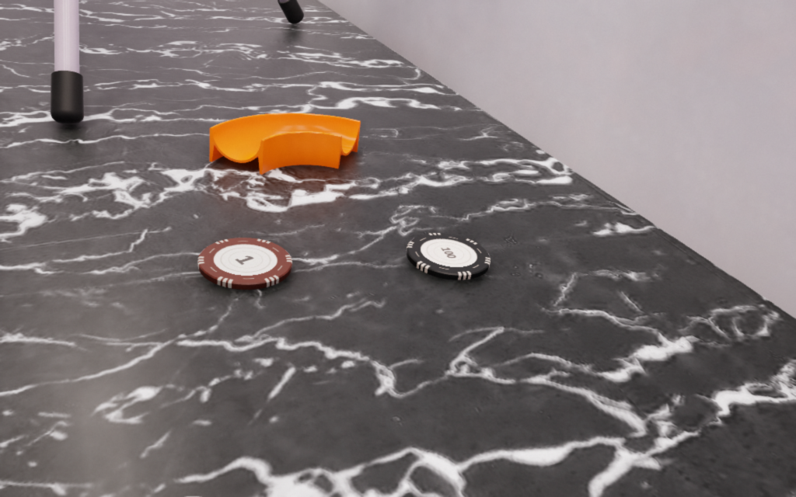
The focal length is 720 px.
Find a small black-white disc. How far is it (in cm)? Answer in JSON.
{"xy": [428, 248], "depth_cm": 33.9}
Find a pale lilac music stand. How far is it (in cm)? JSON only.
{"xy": [68, 60], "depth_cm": 41.6}
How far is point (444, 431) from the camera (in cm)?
23.6
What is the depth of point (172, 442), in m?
0.217
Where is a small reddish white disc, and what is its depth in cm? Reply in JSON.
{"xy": [246, 268], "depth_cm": 30.2}
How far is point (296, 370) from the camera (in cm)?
25.4
